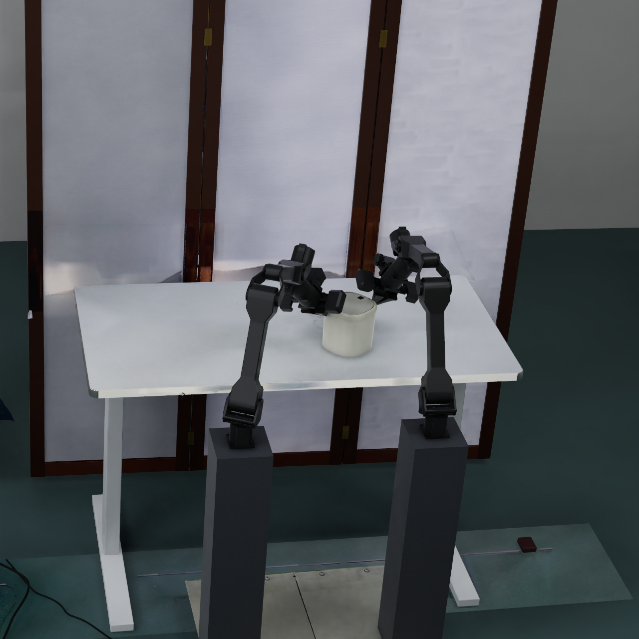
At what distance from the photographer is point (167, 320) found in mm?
4550

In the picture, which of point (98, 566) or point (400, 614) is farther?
point (98, 566)

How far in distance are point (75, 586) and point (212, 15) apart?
5.485 ft

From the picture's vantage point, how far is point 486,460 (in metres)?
5.438

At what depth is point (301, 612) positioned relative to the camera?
454.0 cm

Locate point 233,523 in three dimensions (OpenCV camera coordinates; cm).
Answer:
(-21.5, 50.9, 406.0)

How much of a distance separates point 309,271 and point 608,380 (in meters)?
2.077

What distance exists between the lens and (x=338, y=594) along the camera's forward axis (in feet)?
15.160

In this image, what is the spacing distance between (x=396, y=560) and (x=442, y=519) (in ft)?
0.620

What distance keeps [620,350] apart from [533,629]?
178.0 cm

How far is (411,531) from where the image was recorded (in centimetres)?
418.7

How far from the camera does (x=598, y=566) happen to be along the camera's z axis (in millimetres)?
4955

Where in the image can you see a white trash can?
(359, 337)

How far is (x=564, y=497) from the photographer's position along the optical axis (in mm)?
5273

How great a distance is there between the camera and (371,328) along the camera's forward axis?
4.444m

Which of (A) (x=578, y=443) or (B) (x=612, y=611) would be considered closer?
(B) (x=612, y=611)

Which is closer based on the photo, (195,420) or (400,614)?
(400,614)

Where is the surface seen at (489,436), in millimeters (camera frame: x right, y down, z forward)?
(559, 383, 5347)
